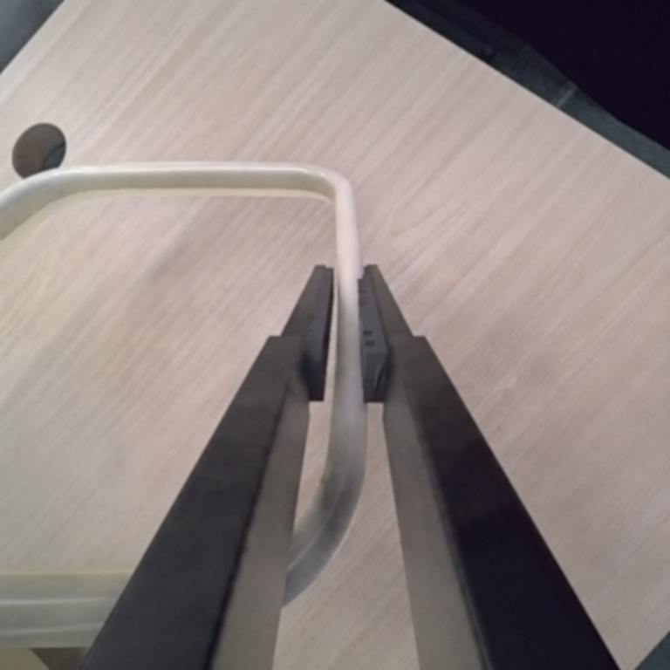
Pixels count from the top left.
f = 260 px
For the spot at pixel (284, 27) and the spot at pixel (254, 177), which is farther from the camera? the spot at pixel (284, 27)
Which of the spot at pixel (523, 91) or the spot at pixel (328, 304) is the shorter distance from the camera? the spot at pixel (328, 304)
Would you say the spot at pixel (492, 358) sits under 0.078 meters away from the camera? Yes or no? no
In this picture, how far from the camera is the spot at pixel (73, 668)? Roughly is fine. 0.17 meters
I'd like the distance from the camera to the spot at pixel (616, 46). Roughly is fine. 0.64 meters
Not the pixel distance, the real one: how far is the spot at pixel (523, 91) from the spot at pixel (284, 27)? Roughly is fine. 0.18 meters
